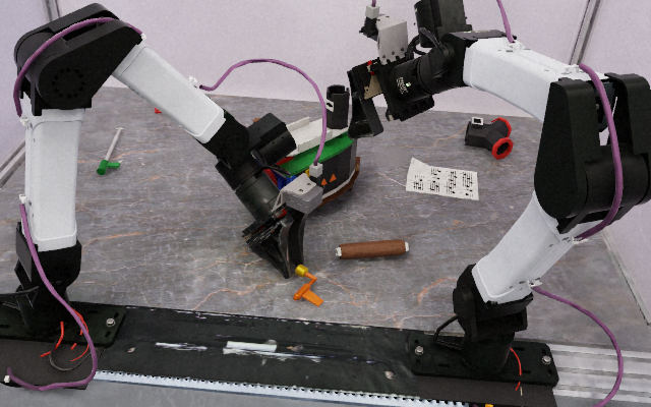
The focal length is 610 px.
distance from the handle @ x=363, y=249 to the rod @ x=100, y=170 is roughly 54.1cm
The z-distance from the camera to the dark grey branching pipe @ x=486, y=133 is 129.5cm.
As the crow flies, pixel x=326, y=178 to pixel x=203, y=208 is 23.2cm.
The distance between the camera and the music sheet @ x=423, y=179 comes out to 121.1cm.
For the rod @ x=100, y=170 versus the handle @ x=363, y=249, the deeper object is the rod.
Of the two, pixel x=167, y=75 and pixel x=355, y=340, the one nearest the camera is pixel x=167, y=75.
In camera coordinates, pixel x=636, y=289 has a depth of 102.2cm.
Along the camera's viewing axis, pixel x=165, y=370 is 80.9cm out.
